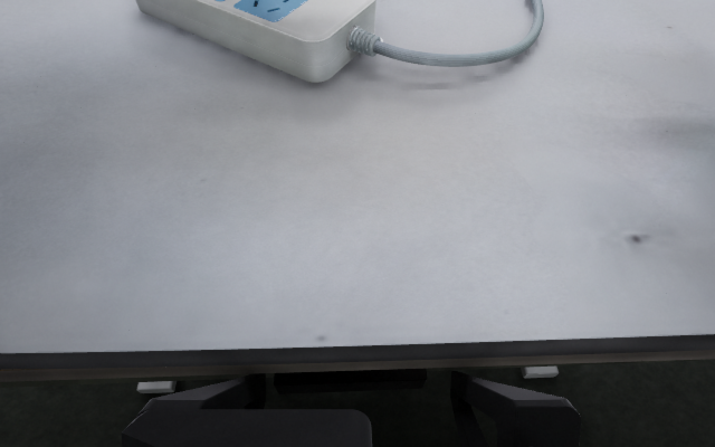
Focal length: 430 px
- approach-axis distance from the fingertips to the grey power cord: 0.07 meters
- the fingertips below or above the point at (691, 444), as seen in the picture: above
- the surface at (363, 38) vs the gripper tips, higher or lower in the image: higher
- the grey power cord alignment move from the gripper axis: right: 0.05 meters, up: 0.16 meters
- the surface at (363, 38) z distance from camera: 0.25 meters
